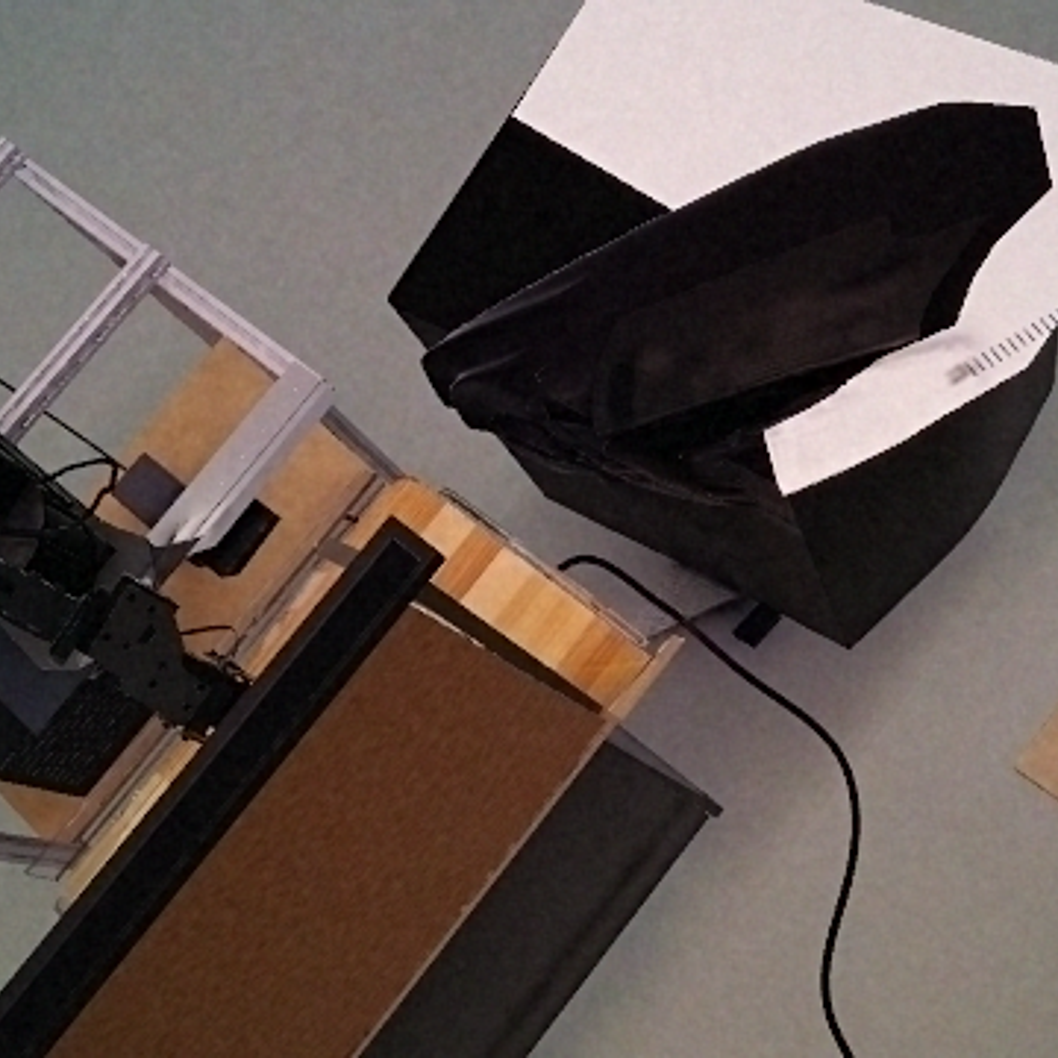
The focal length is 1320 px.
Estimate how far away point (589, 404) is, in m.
1.005
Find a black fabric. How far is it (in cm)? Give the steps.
Position in the image: (624, 321)
Endpoints: (526, 458), (1052, 178)
Apparent span = √((1052 - 526)² + (458 - 178)²) = 596 px
Actual span ≈ 49.6 cm
Depth = focal length × actual span / apparent span = 1320 × 49.6 / 596 = 109.9 cm
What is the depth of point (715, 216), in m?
1.037
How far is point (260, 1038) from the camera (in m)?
0.740
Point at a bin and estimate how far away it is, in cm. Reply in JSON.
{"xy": [809, 556], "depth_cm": 113.7}
